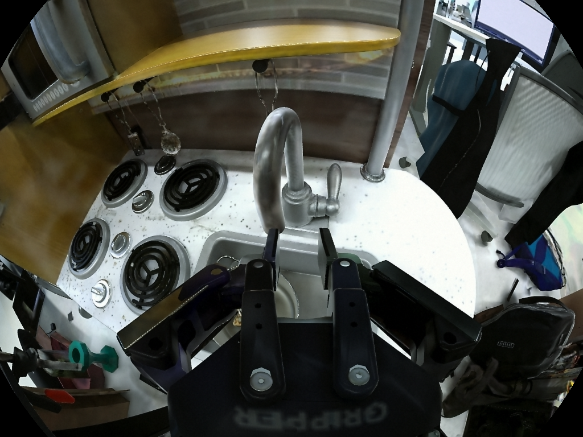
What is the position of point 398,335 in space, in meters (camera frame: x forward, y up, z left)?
(0.086, -0.054, -0.049)

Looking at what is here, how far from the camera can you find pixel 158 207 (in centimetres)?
36.0

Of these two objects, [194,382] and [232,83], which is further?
[232,83]

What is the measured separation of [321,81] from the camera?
0.244 m

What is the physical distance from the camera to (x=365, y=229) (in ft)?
1.035

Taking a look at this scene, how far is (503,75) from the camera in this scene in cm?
22.5

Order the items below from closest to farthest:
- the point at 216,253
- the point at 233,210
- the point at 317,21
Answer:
1. the point at 317,21
2. the point at 216,253
3. the point at 233,210

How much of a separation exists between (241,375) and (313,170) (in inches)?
14.08

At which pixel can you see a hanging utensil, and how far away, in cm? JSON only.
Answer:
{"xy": [171, 143], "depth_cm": 34.8}

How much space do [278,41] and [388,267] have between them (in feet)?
0.496

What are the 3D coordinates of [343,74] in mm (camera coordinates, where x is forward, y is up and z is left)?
(229, 175, -62)

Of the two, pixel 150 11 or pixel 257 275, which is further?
pixel 150 11

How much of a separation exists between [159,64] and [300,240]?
26.6 cm

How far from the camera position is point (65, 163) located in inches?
11.38

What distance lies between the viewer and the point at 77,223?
13.53 inches

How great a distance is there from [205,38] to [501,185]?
2.679 feet

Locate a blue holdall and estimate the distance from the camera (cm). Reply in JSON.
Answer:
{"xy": [535, 259], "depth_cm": 68.8}

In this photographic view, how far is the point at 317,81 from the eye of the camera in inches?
9.69

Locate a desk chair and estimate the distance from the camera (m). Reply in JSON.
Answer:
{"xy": [510, 152], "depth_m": 0.407}

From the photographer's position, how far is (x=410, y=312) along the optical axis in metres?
0.078

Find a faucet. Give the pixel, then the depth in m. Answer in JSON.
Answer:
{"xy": [266, 190], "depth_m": 0.144}
